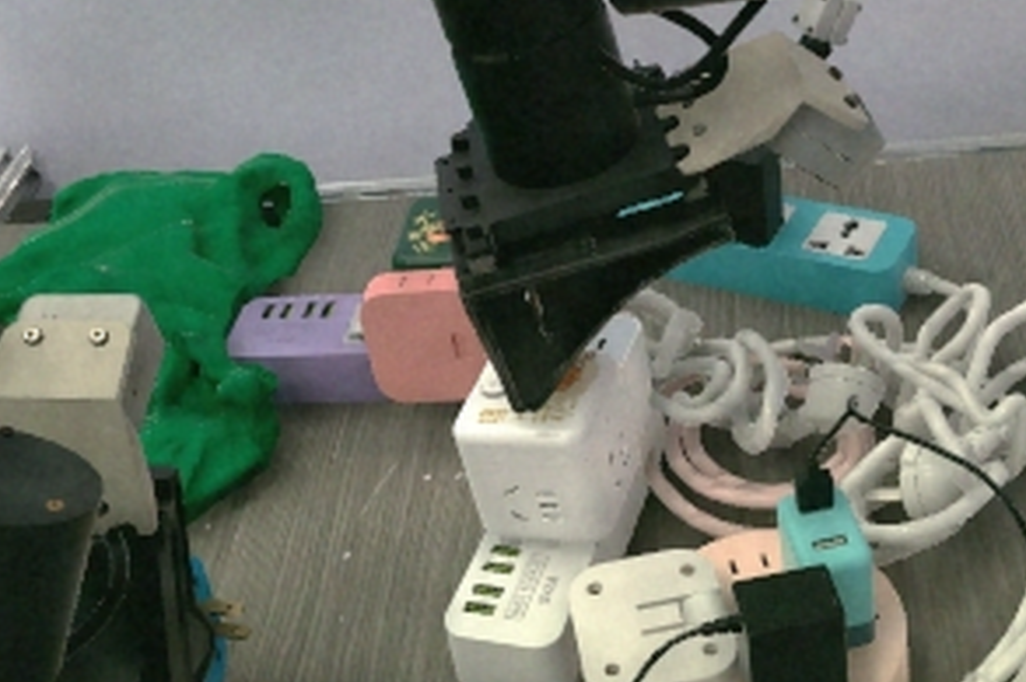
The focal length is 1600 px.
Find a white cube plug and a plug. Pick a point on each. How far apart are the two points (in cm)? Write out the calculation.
White cube plug: at (520, 480), depth ≈ 63.0 cm
Plug: at (814, 508), depth ≈ 58.1 cm
Gap across the image ≈ 10.9 cm
Depth gap = 63.0 - 58.1 = 4.9 cm
Total distance = √(gap across the image² + depth gap²) = √(10.9² + 4.9²) = 12.0 cm
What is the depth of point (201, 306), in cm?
81.7
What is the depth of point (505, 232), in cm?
55.7
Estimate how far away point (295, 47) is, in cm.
100.6
